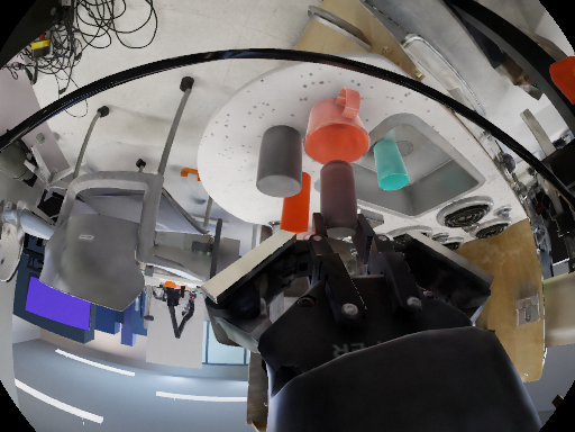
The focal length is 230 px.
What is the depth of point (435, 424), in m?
0.019
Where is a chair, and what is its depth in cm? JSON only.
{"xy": [43, 228], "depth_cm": 80.3}
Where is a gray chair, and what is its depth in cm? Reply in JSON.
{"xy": [127, 214], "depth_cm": 81.4}
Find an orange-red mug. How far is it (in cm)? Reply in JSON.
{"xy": [350, 140], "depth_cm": 20.7}
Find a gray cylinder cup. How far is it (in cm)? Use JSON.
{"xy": [275, 151], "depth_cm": 20.5}
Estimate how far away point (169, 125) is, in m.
0.909
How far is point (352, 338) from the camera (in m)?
0.064
